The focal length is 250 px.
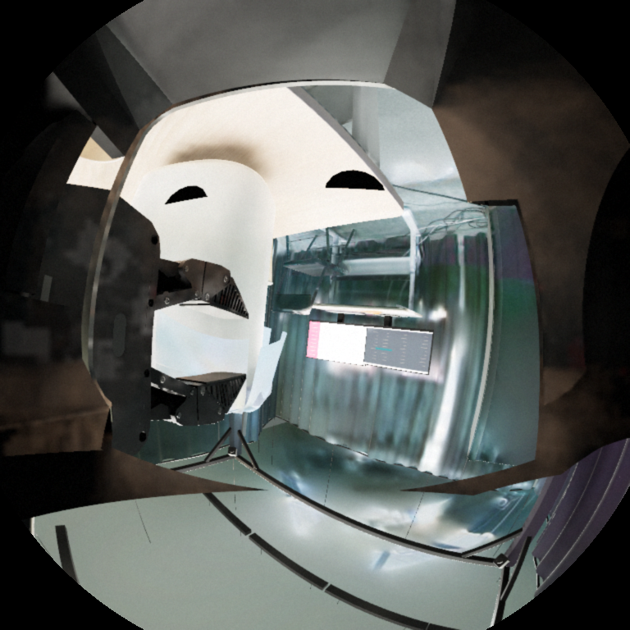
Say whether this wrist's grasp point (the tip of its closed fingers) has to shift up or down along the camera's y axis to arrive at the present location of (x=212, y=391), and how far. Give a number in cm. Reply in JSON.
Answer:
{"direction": "down", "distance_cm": 2.2}

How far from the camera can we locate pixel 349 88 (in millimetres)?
353

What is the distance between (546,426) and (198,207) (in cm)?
24.5

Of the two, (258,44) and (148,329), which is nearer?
(258,44)

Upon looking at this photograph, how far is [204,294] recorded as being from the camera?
0.443 ft

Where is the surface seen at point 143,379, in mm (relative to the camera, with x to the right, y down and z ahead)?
(-57, 22, 67)

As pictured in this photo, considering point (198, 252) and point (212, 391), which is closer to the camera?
point (212, 391)

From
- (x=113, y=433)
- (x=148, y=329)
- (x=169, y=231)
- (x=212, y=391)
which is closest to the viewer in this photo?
(x=113, y=433)

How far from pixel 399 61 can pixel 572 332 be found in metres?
0.035

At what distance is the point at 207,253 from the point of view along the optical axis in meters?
0.196

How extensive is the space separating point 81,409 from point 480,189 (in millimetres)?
43

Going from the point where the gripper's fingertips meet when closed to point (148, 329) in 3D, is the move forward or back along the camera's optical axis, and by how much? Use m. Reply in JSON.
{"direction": "back", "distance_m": 0.134}

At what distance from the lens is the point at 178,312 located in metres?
0.186

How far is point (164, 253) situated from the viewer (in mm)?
188

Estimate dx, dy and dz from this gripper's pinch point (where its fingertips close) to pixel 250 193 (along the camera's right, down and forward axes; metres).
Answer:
(0.005, -0.149, 0.017)

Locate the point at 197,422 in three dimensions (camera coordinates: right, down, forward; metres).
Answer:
(-0.067, 0.061, 0.120)

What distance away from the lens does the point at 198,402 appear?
0.124 m

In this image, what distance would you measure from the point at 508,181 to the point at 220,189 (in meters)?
0.240

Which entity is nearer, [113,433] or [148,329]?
[113,433]

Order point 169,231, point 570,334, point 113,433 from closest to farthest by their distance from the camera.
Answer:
point 570,334 < point 113,433 < point 169,231

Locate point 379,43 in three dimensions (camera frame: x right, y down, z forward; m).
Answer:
(0.008, -0.033, 0.016)

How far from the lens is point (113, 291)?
5.5 cm

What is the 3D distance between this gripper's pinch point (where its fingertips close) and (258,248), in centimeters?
10.5

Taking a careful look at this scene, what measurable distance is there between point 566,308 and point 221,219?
23.3 cm

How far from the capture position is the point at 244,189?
216 millimetres

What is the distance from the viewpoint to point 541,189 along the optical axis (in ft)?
0.034

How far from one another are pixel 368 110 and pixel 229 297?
36.4 cm
